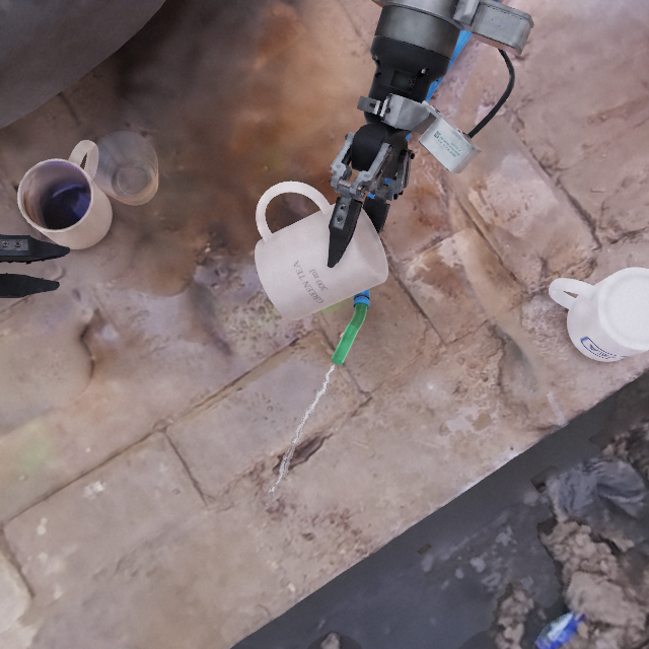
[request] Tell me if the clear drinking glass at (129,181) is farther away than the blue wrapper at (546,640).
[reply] no
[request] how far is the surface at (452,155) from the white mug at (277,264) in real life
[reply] approximately 0.178 m
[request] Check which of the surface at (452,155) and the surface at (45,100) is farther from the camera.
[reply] the surface at (45,100)
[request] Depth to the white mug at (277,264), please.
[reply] approximately 0.768 m
